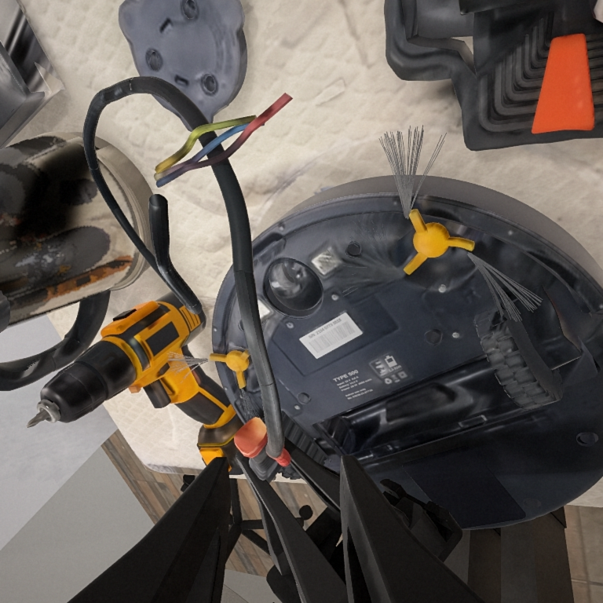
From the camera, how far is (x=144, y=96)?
1.217ft

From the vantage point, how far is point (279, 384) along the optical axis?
39.0cm

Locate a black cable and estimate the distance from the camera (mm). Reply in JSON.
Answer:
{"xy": [264, 461], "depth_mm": 192}

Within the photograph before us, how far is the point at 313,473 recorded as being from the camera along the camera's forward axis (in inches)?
8.32

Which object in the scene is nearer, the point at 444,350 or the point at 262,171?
the point at 444,350

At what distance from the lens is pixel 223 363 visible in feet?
1.36

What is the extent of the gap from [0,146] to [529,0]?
0.47 meters

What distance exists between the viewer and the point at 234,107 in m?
0.35

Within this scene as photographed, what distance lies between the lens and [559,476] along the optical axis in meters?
0.33

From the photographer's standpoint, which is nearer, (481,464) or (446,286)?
(446,286)

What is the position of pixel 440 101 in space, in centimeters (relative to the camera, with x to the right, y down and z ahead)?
(9.4, -13.4, 29.3)

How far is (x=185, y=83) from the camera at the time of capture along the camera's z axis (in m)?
0.33

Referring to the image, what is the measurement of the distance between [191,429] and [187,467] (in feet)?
0.30

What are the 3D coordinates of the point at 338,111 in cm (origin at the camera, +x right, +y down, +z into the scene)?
(2.7, -13.9, 32.0)

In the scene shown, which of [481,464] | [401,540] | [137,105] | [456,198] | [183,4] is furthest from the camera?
[137,105]

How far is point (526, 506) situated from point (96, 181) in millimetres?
402

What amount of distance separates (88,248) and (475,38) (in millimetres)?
318

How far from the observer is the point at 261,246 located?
334mm
